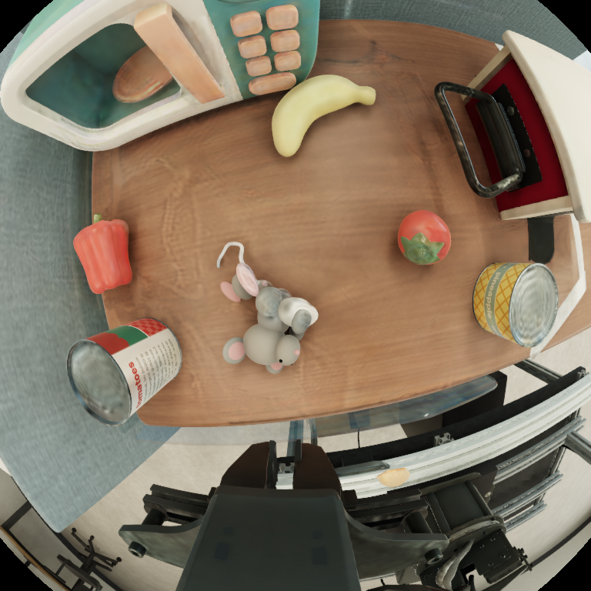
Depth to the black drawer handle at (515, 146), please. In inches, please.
Depth: 5.1 inches.
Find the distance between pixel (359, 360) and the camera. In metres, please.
About 0.205 metres from the camera.
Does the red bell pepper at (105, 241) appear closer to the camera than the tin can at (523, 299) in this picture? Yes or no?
no
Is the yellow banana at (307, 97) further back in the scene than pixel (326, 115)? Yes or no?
no
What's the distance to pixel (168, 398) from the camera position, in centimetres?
About 21.8 centimetres from the camera.
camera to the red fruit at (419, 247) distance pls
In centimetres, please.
Roughly 16.1 centimetres.
